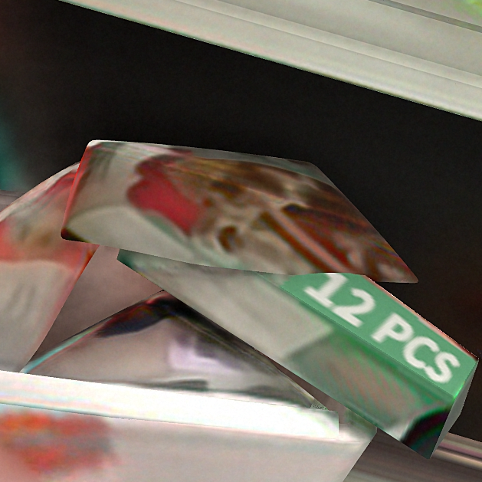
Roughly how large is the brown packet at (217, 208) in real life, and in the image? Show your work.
Real span ≈ 14.9 cm
Opposite edges: (70, 192), (372, 225)
Apparent span = sqrt((372 - 70)^2 + (225 - 192)^2) = 304 px
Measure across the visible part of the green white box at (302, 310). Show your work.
Real span ≈ 5.0 cm
Opposite edges: (272, 359), (327, 272)
Apparent span = sqrt((327 - 272)^2 + (359 - 272)^2) = 103 px
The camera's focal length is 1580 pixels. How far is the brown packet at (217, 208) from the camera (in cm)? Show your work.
Depth = focal length * real span / apparent span = 1580 * 14.9 / 304 = 77.4 cm
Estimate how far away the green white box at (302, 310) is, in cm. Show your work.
Depth = focal length * real span / apparent span = 1580 * 5.0 / 103 = 76.7 cm
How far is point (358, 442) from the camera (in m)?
0.782
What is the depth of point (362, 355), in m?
0.749
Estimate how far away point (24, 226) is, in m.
0.786
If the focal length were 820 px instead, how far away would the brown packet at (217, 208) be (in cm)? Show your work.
Depth = focal length * real span / apparent span = 820 * 14.9 / 304 = 40.2 cm
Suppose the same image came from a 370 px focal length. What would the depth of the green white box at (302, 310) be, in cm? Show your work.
Depth = focal length * real span / apparent span = 370 * 5.0 / 103 = 18.0 cm
